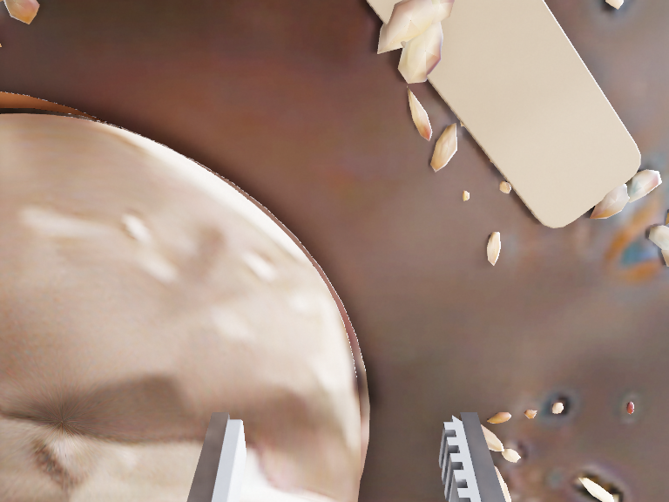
**More than 20cm between the camera and the flat beige stick seen at (511,103)?
A) Yes
B) No**
B)

**Find the distance between the surface at (659,148) and the flat beige stick seen at (511,103).
A) 3.6cm
B) 10.5cm
C) 6.2cm
D) 2.1cm**
A)

**distance from camera to the surface at (546,209)?
A) 33.4cm
B) 21.3cm
C) 52.5cm
D) 13.5cm**
D)

**Taking depth into account, what's the distance between the surface at (67,170) and the surface at (547,267)?
A) 67.0cm
B) 11.0cm
C) 36.7cm
D) 20.1cm**
B)

**How far off is the surface at (250,297) from whoever took this picture?
A) 26.8cm
B) 13.8cm
C) 101.4cm
D) 52.1cm**
B)

